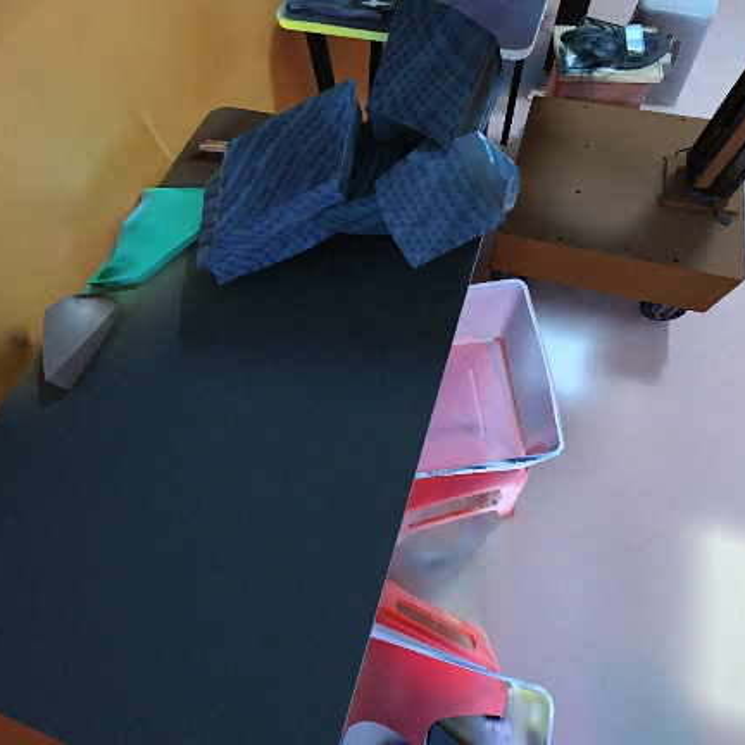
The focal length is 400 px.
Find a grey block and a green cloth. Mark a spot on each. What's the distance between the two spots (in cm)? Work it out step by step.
Grey block: pixel (75, 345), depth ≈ 47.4 cm
Green cloth: pixel (164, 228), depth ≈ 56.0 cm
Offset in the image plane ≈ 17.8 cm
Depth offset = 56.0 - 47.4 = 8.6 cm
Total distance = sqrt(offset in the image plane^2 + depth offset^2) = sqrt(17.8^2 + 8.6^2) = 19.8 cm
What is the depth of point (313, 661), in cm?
36.2
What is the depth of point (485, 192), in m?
0.441
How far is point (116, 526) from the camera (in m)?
0.415
